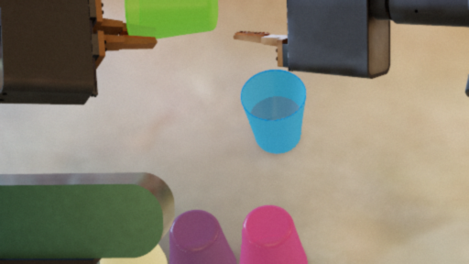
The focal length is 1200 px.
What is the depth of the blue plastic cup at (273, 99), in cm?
145.7
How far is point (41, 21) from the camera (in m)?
1.135
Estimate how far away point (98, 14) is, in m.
1.166
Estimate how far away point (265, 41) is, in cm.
118.3
